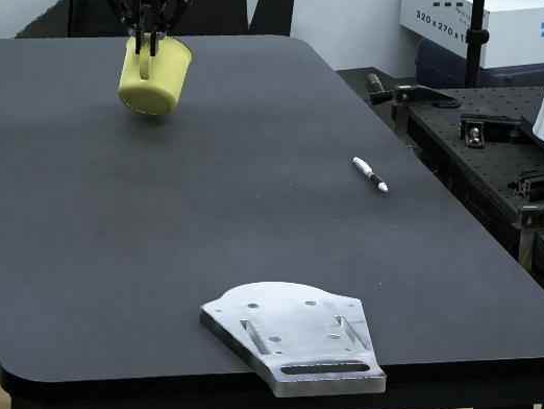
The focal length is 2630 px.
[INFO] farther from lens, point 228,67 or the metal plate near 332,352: Point 228,67
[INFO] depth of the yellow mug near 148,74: 3.7 m
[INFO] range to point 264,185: 3.5 m
